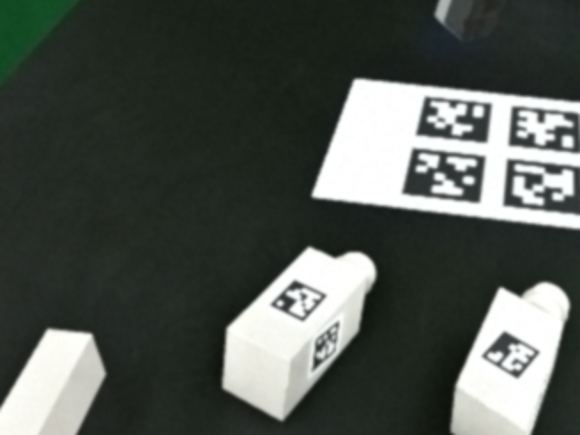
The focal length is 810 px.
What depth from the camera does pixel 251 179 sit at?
496 mm

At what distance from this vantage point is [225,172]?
1.650 ft

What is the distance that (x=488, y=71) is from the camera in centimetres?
57.3

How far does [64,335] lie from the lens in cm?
37.7

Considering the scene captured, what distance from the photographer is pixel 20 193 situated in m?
0.500

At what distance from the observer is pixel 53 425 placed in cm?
35.1

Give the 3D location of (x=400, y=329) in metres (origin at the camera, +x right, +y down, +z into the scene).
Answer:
(0.056, 0.056, 0.400)

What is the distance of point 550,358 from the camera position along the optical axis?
0.336m

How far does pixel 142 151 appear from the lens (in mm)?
524

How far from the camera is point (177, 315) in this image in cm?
41.9
